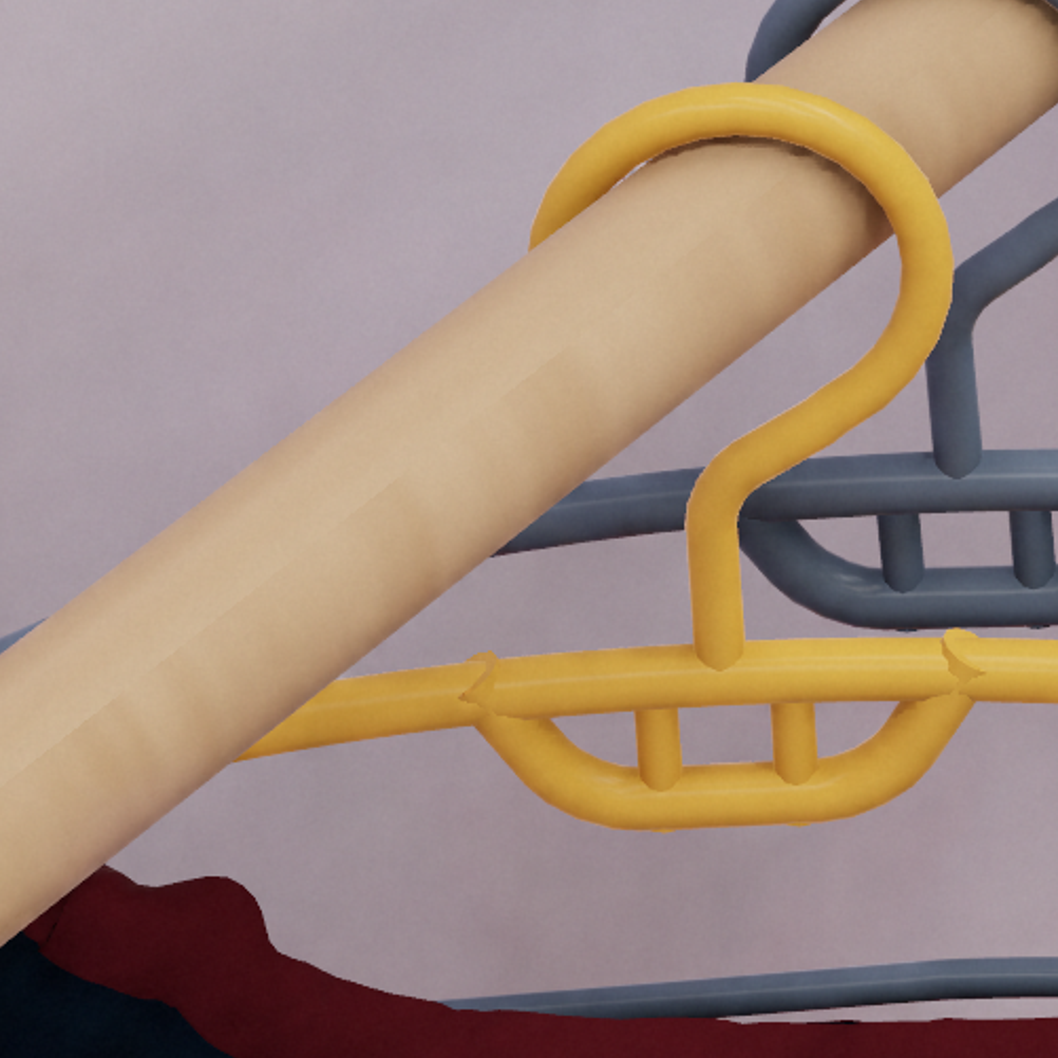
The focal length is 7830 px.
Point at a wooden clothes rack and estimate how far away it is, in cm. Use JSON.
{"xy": [1, 841], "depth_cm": 88.6}
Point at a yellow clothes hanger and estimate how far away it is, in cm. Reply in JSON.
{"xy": [1008, 672], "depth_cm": 102.6}
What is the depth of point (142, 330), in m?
1.223
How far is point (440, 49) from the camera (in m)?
1.235
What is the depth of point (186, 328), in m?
1.229
